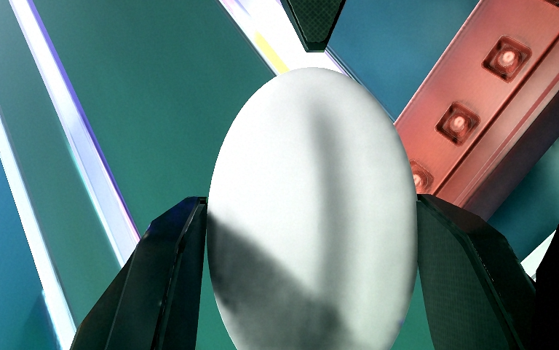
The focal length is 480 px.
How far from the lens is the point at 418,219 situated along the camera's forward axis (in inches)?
4.38

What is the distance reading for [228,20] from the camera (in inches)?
17.28

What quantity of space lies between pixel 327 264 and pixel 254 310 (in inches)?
0.75

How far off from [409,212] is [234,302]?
0.145 feet

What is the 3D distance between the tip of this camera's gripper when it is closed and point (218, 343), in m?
0.34

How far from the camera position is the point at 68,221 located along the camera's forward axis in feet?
1.97

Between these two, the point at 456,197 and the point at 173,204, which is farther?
the point at 173,204

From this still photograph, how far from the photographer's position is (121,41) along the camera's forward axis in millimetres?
545

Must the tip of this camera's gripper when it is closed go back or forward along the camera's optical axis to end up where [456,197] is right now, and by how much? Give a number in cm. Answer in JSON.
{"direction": "forward", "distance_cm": 11.8}

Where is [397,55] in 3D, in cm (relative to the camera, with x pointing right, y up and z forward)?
(8.0, 8.1, 33.1)

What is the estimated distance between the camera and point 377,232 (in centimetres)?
10.9

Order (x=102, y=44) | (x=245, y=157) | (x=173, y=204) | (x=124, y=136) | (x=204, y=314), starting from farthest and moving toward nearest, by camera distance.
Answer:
(x=102, y=44), (x=124, y=136), (x=173, y=204), (x=204, y=314), (x=245, y=157)

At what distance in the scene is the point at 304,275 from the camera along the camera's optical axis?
0.350 ft

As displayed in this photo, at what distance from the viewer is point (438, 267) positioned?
9.8 cm

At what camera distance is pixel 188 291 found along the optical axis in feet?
0.30

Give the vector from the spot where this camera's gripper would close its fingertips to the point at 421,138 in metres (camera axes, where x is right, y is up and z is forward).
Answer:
(0.064, 0.025, 0.128)

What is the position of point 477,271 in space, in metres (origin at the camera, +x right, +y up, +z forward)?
(0.033, -0.016, 0.081)

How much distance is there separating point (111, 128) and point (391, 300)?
1.631ft

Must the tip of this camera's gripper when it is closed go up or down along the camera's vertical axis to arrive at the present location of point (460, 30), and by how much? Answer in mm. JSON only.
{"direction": "up", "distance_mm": 77}

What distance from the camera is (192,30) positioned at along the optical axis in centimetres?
46.9

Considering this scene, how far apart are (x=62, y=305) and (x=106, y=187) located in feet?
0.55

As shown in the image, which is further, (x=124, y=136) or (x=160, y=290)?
(x=124, y=136)

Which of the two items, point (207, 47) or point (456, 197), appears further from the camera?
point (207, 47)

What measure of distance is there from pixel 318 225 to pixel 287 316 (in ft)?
0.07

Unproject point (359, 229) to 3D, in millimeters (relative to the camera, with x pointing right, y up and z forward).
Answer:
(18, -12, 110)

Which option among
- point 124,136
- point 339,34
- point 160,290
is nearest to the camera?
point 160,290
